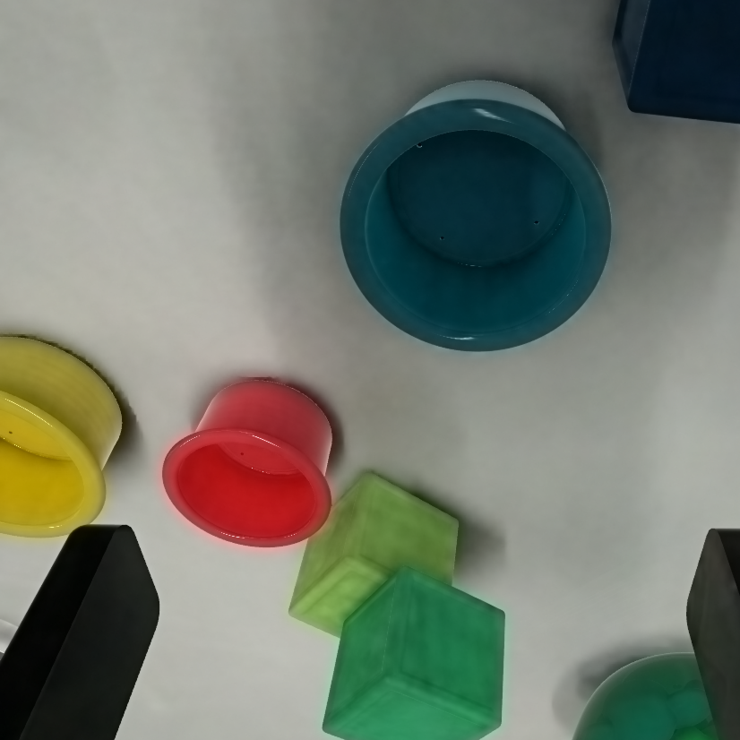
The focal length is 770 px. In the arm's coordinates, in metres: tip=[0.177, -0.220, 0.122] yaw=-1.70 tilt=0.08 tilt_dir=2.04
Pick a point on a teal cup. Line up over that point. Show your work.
Teal cup: pixel (496, 164)
Going straight down, the gripper lands at: (470, 129)
Offset right in the picture ~ 0.009 m
Offset up in the picture ~ -0.012 m
Picture right, in the arm's axes = (cos(yaw), sin(yaw)) = (cos(-1.70), sin(-1.70)) = (-0.129, -0.992)
Picture up, in the arm's axes = (-sin(yaw), cos(yaw)) = (0.992, -0.129)
Move = offset right * picture right + offset up * picture up = 0.009 * (-0.129, -0.992) + (-0.012) * (0.992, -0.129) = (-0.013, -0.007) m
Goal = tip + move = (0.177, -0.220) + (-0.013, -0.007) = (0.164, -0.227) m
Length of the move = sqrt((-0.013)**2 + (-0.007)**2) = 0.015 m
Lined up before moving (within 0.02 m)? 0.015 < 0.02, so yes
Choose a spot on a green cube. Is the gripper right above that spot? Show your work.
Green cube: pixel (429, 709)
Going straight down, the gripper lands at: (470, 129)
Offset right in the picture ~ -0.008 m
Offset up in the picture ~ -0.184 m
Picture right, in the arm's axes = (cos(yaw), sin(yaw)) = (cos(-1.70), sin(-1.70)) = (-0.129, -0.992)
Picture up, in the arm's axes = (-sin(yaw), cos(yaw)) = (0.992, -0.129)
Move = offset right * picture right + offset up * picture up = -0.008 * (-0.129, -0.992) + (-0.184) * (0.992, -0.129) = (-0.181, 0.032) m
Goal = tip + move = (0.177, -0.220) + (-0.181, 0.032) = (-0.004, -0.188) m
Length of the move = sqrt((-0.181)**2 + 0.032**2) = 0.184 m
Lined up (within 0.02 m)? 0.184 >= 0.02, so no
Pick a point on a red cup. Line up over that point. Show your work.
Red cup: pixel (246, 456)
Going straight down, the gripper lands at: (470, 129)
Offset right in the picture ~ -0.101 m
Offset up in the picture ~ -0.151 m
Picture right, in the arm's axes = (cos(yaw), sin(yaw)) = (cos(-1.70), sin(-1.70)) = (-0.129, -0.992)
Picture up, in the arm's axes = (-sin(yaw), cos(yaw)) = (0.992, -0.129)
Move = offset right * picture right + offset up * picture up = -0.101 * (-0.129, -0.992) + (-0.151) * (0.992, -0.129) = (-0.137, 0.120) m
Goal = tip + move = (0.177, -0.220) + (-0.137, 0.120) = (0.040, -0.100) m
Length of the move = sqrt((-0.137)**2 + 0.120**2) = 0.182 m
Lined up before moving (within 0.02 m)? 0.182 >= 0.02, so no
